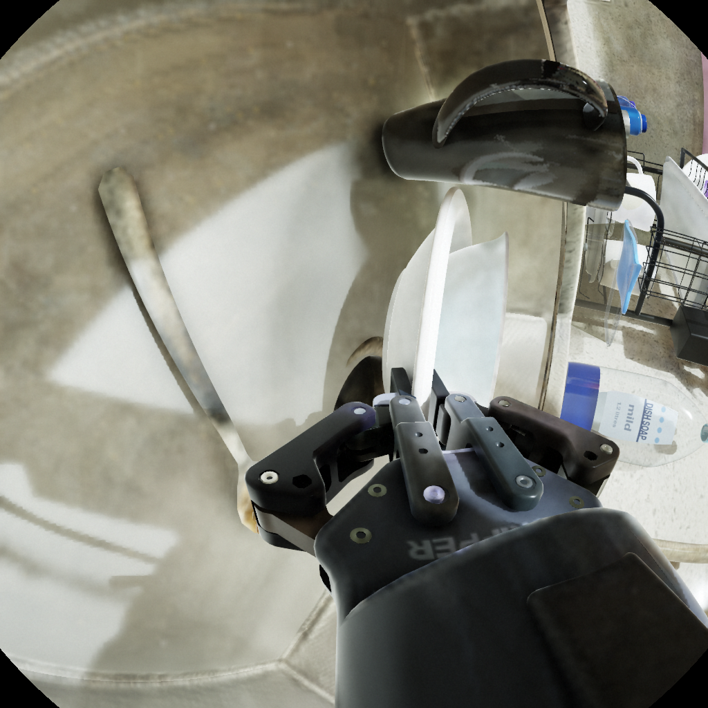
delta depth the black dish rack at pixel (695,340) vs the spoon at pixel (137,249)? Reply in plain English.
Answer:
Depth difference is 0.208 metres.
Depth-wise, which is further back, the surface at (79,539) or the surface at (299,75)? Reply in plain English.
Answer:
The surface at (299,75) is further away.
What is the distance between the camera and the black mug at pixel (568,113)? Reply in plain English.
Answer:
Looks like 0.105 metres.
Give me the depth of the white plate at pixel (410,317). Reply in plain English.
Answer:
Somewhere near 0.162 metres.
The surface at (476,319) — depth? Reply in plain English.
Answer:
The surface at (476,319) sits about 0.186 metres away.
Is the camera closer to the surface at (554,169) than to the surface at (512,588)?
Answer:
No.
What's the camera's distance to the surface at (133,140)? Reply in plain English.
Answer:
The depth is 0.074 metres.
